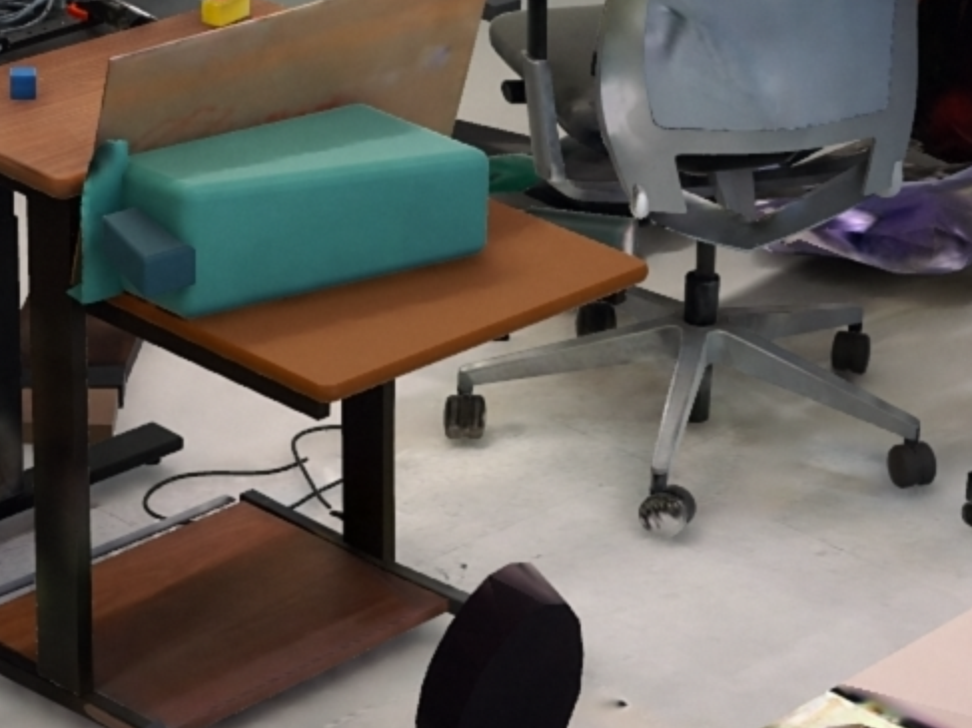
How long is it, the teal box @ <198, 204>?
0.48 metres.
